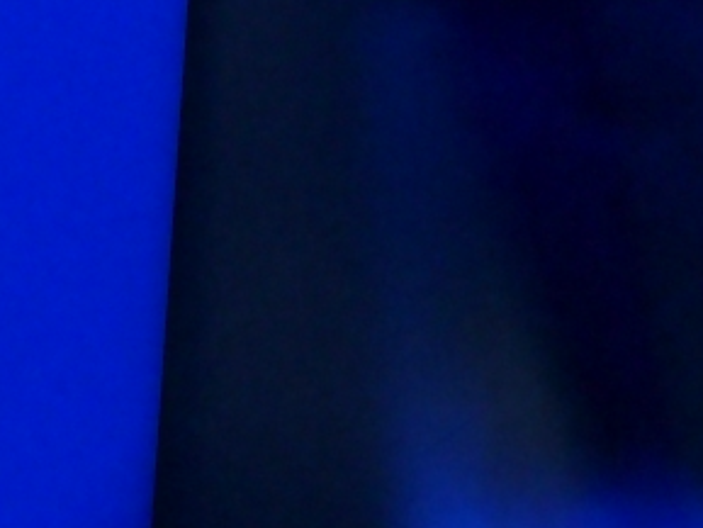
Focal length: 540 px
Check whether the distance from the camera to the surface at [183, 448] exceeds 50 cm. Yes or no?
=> no
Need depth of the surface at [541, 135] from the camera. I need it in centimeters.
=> approximately 27.1 cm
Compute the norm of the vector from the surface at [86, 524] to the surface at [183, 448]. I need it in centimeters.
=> approximately 6.2 cm
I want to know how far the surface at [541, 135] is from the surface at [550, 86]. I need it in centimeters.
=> approximately 2.7 cm
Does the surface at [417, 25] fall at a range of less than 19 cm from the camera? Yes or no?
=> no
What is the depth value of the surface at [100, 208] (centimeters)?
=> approximately 17.8 cm
